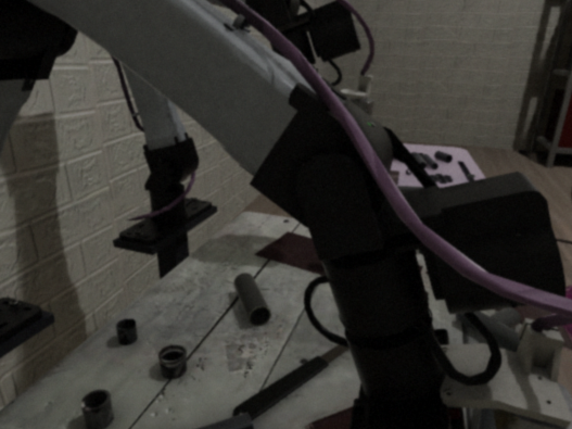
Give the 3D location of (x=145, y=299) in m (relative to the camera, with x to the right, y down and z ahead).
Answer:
(-0.192, 0.116, 0.575)

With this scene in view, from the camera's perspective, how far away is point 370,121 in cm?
25.0

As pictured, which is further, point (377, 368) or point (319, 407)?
point (319, 407)

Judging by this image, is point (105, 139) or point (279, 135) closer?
point (279, 135)

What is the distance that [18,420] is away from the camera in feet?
1.28

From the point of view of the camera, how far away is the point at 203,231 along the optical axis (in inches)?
55.66

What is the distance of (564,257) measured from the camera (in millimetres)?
1371

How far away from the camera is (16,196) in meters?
0.72

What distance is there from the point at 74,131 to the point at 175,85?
0.70 meters

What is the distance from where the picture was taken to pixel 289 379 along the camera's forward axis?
434 millimetres

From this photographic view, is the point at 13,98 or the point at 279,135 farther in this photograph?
the point at 13,98

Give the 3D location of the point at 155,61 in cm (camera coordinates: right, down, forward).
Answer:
(-7.1, -8.3, 22.7)

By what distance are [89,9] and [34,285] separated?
2.308 ft

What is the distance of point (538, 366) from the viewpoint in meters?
0.27

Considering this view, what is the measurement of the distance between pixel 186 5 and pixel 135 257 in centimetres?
93.8

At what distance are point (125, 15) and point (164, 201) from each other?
53.9 centimetres

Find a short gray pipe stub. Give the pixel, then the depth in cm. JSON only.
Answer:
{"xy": [102, 412], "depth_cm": 37.5}

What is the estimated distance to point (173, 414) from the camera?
1.306ft
